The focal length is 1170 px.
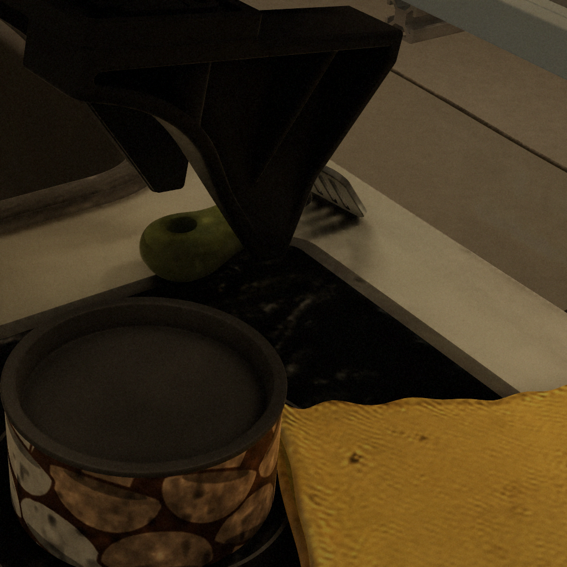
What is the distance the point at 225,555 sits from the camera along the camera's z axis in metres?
0.263

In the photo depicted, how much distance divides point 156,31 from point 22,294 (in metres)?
0.133

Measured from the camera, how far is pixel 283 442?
0.287m

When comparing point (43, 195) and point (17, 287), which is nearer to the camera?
point (17, 287)

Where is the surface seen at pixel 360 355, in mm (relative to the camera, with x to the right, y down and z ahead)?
(22, 21, 333)

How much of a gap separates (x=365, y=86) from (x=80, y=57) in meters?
0.097

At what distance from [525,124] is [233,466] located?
1941mm

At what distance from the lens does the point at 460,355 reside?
1.102 feet

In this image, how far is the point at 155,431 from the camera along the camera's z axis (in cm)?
25.9

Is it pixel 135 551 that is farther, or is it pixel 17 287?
pixel 17 287

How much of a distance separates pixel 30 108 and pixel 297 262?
0.586 feet

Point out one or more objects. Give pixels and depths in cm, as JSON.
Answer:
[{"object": "round container", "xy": [92, 464], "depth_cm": 23.9}]

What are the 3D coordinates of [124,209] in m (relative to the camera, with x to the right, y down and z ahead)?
(-0.054, -0.025, 0.400)

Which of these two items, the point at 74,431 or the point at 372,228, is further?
the point at 372,228

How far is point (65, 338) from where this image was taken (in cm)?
28.2

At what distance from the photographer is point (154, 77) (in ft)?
0.891

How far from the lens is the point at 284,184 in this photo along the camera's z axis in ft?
1.080

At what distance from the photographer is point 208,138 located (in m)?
0.282
